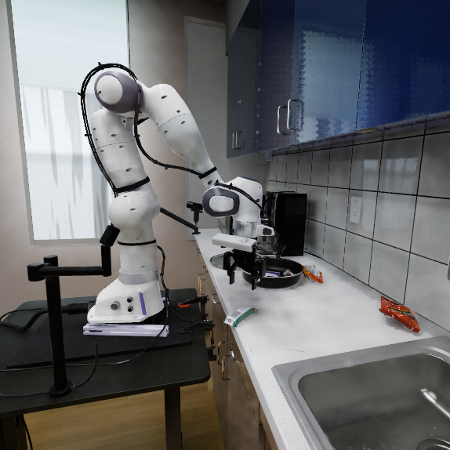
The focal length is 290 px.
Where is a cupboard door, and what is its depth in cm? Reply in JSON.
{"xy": [233, 117], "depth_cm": 208.3}
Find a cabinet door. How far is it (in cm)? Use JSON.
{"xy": [237, 419], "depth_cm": 104.5}
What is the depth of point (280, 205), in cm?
160.6
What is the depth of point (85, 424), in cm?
153.4
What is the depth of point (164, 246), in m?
2.53
